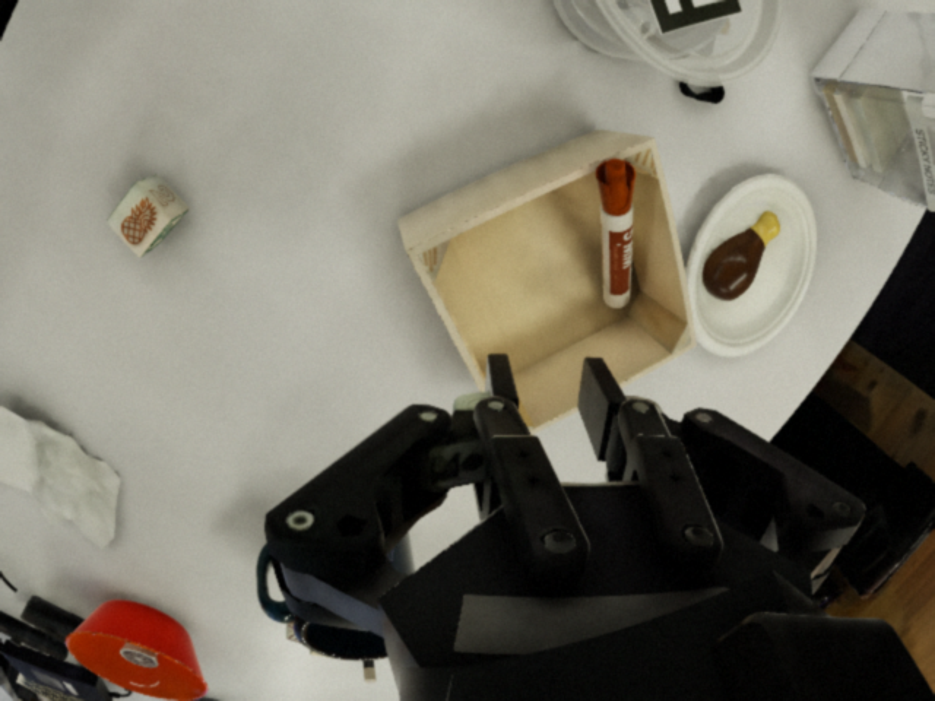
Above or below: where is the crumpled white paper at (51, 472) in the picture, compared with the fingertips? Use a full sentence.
The crumpled white paper at (51, 472) appears below the fingertips in the picture.
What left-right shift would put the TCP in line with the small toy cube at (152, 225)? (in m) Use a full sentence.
I need to move sideways to line up with the small toy cube at (152, 225), and the move is 0.190 m left.
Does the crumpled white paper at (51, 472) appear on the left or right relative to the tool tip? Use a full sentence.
To center on the crumpled white paper at (51, 472), the arm must translate left.
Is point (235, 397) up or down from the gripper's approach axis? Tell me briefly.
The gripper should go down.
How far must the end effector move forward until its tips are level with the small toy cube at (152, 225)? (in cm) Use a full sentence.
Along where the gripper points, the separation between its tips and the small toy cube at (152, 225) is 4.9 cm.
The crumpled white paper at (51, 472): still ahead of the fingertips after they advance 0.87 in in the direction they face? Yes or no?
Yes.
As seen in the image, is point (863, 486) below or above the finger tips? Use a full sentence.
In the image, point (863, 486) is below the finger tips.
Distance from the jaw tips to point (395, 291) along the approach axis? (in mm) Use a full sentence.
Along where the gripper points, the separation between its tips and point (395, 291) is 112 mm.
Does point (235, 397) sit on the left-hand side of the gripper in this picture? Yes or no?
Yes.
